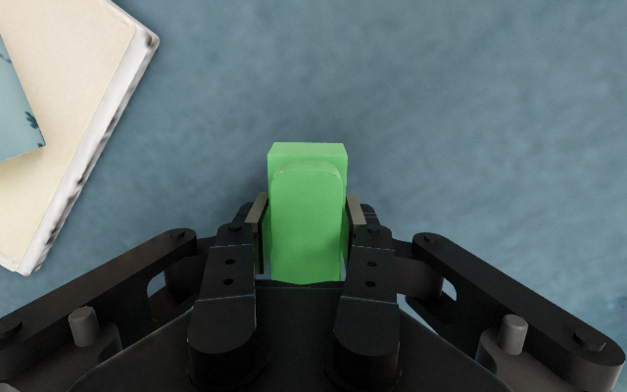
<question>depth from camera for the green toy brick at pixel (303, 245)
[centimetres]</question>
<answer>13.3cm</answer>
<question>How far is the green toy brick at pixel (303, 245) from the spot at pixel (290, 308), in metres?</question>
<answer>0.054m</answer>
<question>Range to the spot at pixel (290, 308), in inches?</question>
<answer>3.1in</answer>
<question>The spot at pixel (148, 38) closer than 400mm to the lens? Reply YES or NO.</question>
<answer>YES</answer>
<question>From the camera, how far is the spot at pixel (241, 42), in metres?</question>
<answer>0.211m</answer>
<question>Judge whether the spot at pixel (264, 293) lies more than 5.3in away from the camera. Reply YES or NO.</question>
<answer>NO</answer>
